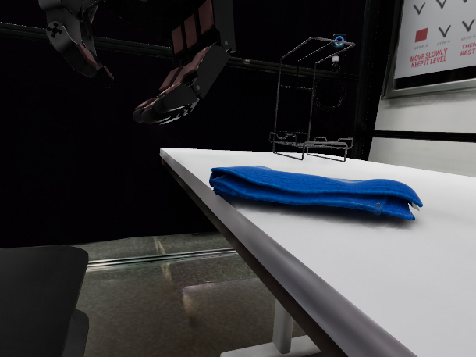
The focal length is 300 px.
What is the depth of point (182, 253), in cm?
153.2
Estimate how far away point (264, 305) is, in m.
1.183
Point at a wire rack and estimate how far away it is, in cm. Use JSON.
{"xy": [318, 38], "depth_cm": 64.1}
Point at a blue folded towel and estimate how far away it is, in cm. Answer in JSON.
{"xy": [279, 186], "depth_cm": 21.9}
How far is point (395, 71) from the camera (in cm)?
188.5
